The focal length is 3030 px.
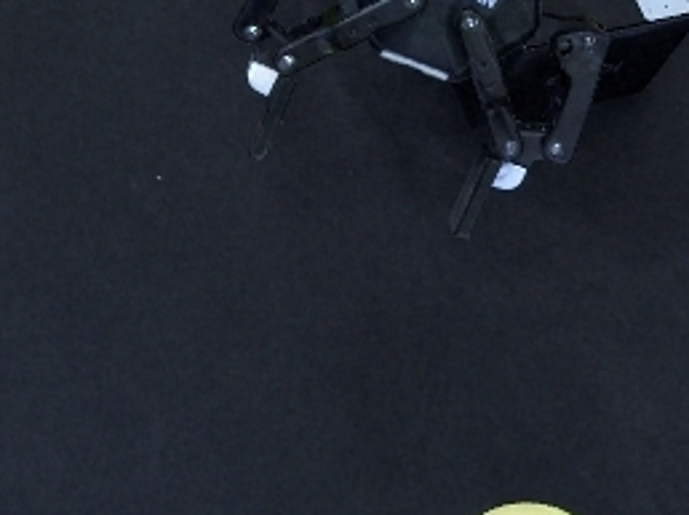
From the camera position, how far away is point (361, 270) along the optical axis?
1.427 metres

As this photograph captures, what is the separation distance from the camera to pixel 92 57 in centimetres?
143.6

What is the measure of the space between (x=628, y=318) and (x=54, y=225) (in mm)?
282

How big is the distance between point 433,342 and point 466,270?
0.144 ft

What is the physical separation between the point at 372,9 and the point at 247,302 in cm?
22.2

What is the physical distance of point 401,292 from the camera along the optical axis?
4.688 ft

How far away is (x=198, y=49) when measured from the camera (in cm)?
145.6

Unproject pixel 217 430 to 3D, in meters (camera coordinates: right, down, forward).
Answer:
(-0.057, 0.078, 1.367)

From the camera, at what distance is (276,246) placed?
4.657ft

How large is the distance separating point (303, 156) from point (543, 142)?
22.0 cm

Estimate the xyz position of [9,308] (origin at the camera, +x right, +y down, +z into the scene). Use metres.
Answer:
(-0.150, 0.023, 1.363)

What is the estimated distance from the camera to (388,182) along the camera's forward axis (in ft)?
4.770

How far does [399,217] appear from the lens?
144.7 centimetres

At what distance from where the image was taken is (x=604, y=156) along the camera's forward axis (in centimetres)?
149.9

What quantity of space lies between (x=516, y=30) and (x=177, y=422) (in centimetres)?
25.5

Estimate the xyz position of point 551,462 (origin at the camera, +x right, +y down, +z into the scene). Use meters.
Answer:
(0.097, 0.096, 1.412)

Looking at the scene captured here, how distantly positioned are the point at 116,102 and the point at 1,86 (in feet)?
0.179

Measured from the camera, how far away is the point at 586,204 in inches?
58.39
